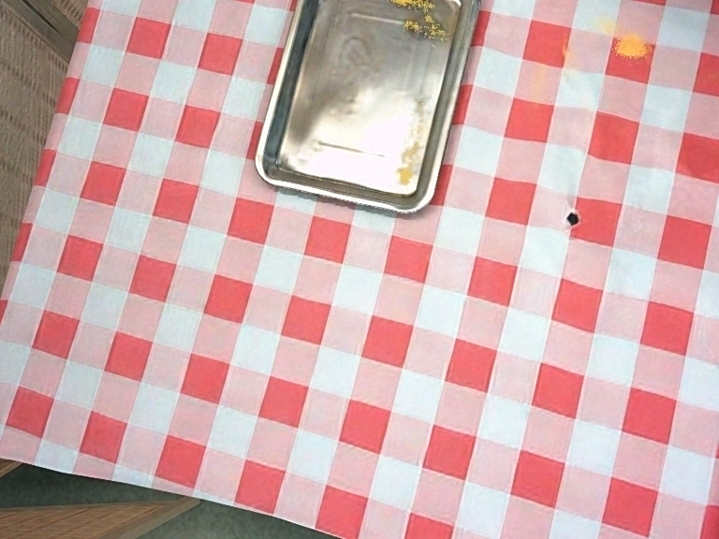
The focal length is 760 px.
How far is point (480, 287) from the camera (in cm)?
70.1
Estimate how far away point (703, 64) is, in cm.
70.7
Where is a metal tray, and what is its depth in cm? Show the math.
Position in the image: (367, 152)
Edges: (278, 69), (454, 112)
Size in pixels = √((454 − 278)² + (112 − 69)²) = 181 px
Actual size ≈ 17.8 cm
Depth = focal length × actual size ÷ size in pixels = 760 × 17.8 ÷ 181 = 74.7 cm
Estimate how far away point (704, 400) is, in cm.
66.4
